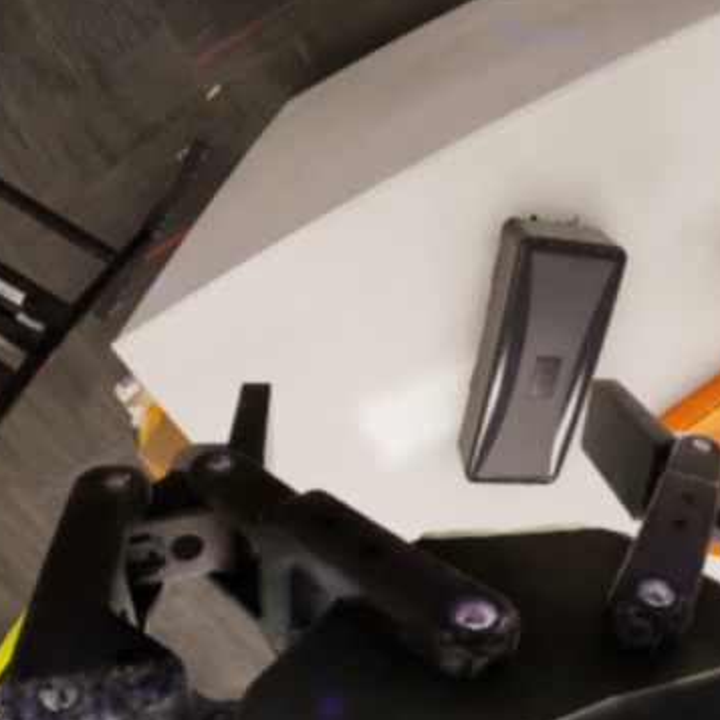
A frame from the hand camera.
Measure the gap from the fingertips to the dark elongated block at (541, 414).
about 115 millimetres
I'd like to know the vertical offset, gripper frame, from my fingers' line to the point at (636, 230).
up 33 millimetres
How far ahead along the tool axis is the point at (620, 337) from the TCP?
about 102 millimetres
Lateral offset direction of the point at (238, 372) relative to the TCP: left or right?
left
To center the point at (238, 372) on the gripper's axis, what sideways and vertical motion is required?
left 67 millimetres and down 40 millimetres
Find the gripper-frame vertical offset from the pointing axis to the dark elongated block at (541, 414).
down 48 millimetres
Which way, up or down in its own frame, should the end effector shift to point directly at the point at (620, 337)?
down
